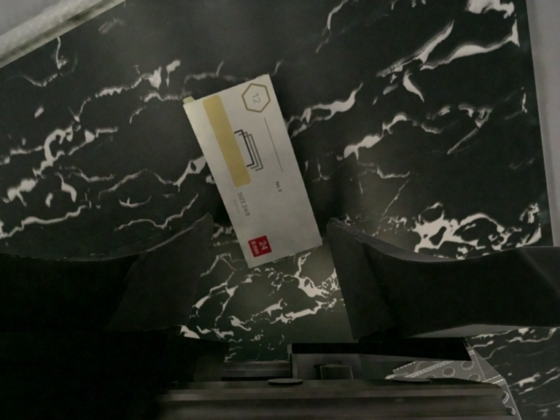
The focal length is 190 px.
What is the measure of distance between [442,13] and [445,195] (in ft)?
0.408

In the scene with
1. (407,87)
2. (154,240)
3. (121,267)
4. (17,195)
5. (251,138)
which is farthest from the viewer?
(17,195)

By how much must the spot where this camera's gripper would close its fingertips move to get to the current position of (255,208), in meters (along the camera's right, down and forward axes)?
(-0.009, -0.004, -0.014)

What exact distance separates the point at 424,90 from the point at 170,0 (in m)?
0.186

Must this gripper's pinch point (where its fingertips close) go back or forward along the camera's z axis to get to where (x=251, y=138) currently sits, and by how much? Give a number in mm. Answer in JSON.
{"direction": "back", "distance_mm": 24}

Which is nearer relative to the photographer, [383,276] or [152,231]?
[383,276]

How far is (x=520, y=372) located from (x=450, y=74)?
290 mm

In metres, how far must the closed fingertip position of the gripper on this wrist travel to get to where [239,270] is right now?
0.067

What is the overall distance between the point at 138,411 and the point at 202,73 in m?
0.172

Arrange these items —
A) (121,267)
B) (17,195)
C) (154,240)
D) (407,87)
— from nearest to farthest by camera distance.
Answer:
(121,267), (154,240), (407,87), (17,195)

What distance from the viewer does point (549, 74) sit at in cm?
14.0

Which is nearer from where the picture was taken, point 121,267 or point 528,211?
point 121,267

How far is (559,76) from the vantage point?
0.136 meters

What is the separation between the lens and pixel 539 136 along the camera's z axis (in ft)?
0.468

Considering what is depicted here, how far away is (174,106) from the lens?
0.142m

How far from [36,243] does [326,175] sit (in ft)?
0.848

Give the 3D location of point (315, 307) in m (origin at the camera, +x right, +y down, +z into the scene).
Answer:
(0.033, 0.091, 0.178)

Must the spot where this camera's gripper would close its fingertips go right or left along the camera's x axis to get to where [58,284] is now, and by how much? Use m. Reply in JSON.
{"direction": "left", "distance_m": 0.048}

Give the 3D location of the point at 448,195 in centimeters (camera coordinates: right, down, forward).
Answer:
(13.6, -1.2, 15.3)

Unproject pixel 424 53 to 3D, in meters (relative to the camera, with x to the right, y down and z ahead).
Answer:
(0.100, -0.108, 0.132)

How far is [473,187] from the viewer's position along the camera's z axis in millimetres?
151

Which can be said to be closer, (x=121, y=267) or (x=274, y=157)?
(x=121, y=267)

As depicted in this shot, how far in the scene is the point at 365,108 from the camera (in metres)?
0.140

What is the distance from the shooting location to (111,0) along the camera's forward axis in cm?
14.1

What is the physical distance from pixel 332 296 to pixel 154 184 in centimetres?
18.1

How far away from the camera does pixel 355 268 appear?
10.0cm

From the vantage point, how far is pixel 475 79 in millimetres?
135
